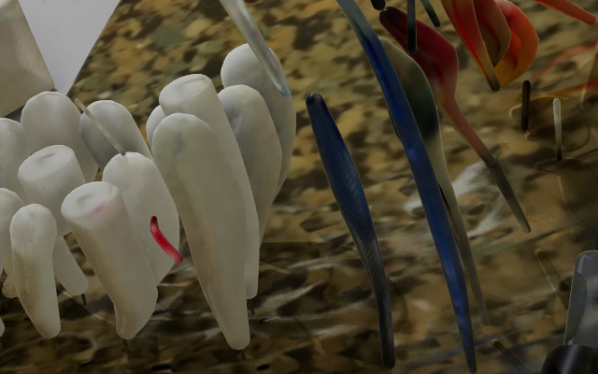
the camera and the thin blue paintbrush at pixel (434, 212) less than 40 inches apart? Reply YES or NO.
YES

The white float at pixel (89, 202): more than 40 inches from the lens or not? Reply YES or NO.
NO

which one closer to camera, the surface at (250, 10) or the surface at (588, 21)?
the surface at (588, 21)

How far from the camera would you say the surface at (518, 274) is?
19.1 inches

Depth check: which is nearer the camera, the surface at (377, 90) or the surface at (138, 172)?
the surface at (138, 172)

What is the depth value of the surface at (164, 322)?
20.2 inches

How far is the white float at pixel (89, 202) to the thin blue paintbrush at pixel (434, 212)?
4.0 inches

